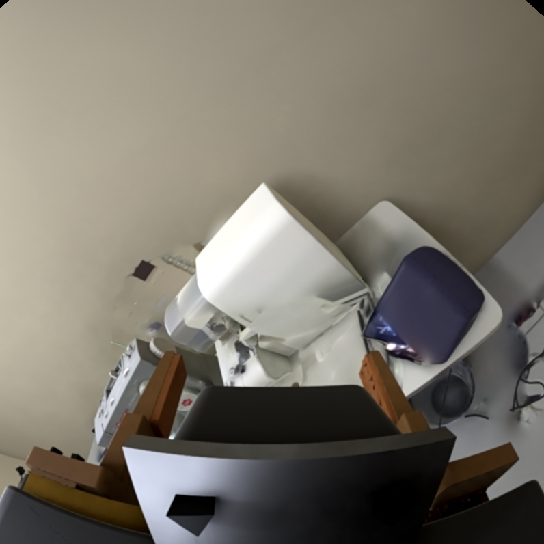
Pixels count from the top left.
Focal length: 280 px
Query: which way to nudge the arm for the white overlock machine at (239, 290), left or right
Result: For the white overlock machine at (239, 290), it's left.
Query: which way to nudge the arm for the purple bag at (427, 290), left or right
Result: For the purple bag at (427, 290), it's right.
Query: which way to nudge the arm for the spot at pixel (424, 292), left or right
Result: For the spot at pixel (424, 292), it's right.
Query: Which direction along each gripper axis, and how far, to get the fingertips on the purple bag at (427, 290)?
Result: Go 0.266 meters to the right, 0.109 meters down and 0.287 meters forward.
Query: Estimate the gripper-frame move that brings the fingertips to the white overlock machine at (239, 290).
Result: In the end effector's own frame, reaching the white overlock machine at (239, 290) takes a move of 0.050 meters to the left, 0.143 meters down and 0.343 meters forward.
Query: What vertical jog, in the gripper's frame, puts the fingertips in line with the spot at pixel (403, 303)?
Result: In the gripper frame, the vertical correction needed to align with the spot at pixel (403, 303) is 0.142 meters down.
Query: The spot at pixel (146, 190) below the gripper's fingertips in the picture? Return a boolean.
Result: False.
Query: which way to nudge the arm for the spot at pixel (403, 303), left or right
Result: For the spot at pixel (403, 303), it's right.
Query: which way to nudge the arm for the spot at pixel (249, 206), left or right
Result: For the spot at pixel (249, 206), it's left.
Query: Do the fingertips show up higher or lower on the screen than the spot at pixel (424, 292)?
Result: The fingertips are lower in the picture.
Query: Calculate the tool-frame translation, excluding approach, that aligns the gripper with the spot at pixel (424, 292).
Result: The alignment correction needed for the spot at pixel (424, 292) in the gripper's frame is 0.262 meters to the right and 0.114 meters down.
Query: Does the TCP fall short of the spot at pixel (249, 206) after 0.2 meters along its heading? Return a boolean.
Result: true
